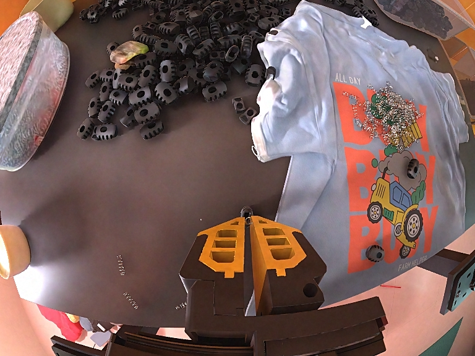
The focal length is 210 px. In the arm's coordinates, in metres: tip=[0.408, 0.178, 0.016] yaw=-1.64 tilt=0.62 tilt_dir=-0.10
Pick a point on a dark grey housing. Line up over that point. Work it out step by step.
Dark grey housing: pixel (246, 45)
Going straight down, the gripper lands at: (245, 218)
Error right in the picture ~ 0.001 m
Error up in the picture ~ 0.144 m
Picture right, in the arm's axes = (cos(yaw), sin(yaw)) = (cos(-1.64), sin(-1.64)) = (-0.069, -0.998)
Picture up, in the arm's axes = (-sin(yaw), cos(yaw)) = (0.998, -0.069)
Move = error right * picture right + error up * picture up = 0.001 * (-0.069, -0.998) + 0.144 * (0.998, -0.069) = (0.144, -0.011) m
New position = tip + move = (0.408, 0.178) + (0.144, -0.011) = (0.552, 0.167) m
Distance to move = sqrt(0.144**2 + (-0.011)**2) = 0.144 m
Lined up to begin with (within 0.02 m)? 0.144 >= 0.02, so no
